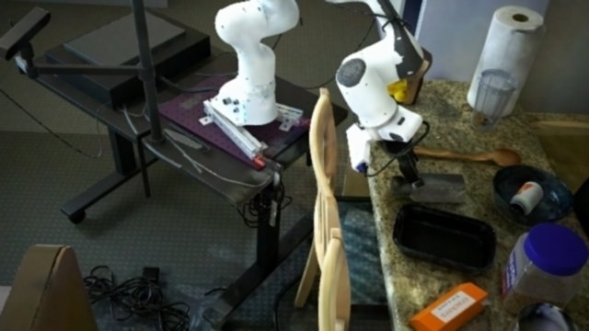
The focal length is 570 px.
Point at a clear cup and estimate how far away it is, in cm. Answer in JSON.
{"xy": [499, 89], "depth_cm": 149.9}
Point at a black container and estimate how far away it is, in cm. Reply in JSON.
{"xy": [464, 240], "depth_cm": 131.2}
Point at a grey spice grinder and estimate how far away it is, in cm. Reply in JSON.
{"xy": [451, 185], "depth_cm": 137.0}
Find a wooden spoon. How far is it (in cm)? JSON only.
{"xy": [502, 157], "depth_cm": 152.6}
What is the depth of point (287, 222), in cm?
262.1
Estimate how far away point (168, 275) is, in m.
2.371
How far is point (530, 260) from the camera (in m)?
1.093
